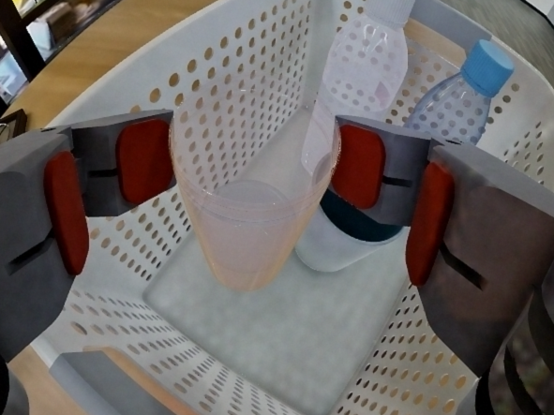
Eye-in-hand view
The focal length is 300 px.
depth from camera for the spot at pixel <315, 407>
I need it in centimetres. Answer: approximately 24.3 centimetres
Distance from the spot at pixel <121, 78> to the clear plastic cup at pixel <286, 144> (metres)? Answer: approximately 0.096 metres
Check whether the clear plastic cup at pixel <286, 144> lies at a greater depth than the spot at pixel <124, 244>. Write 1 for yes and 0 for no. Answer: 0
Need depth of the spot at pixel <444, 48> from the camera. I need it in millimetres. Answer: approximately 544 millimetres
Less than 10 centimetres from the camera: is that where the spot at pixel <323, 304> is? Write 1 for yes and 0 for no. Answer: 0
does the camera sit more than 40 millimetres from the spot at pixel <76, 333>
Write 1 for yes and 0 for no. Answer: 1
